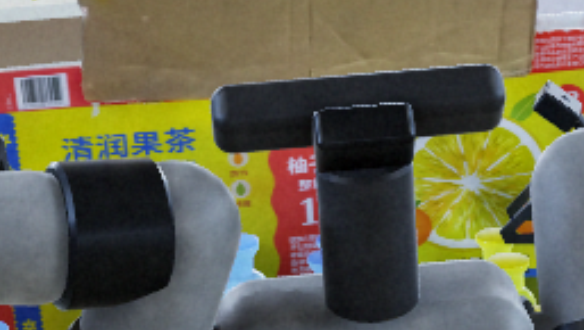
Input: What depth does the camera see the point at (212, 285) at? Measure in mm.
Output: 1166 millimetres
Input: What is the depth value of the point at (505, 190)? Measure in mm.
Output: 1938 millimetres
Input: Please compare the point at (432, 92) and the point at (89, 114) and say which is nearer to the camera.
Output: The point at (432, 92)
Input: Estimate the distance between the camera and the point at (169, 253). Measure in mm.
Output: 1140 millimetres
Input: How far off is the point at (76, 196) from whoever took this picture? Measure in mm.
Output: 1125 millimetres
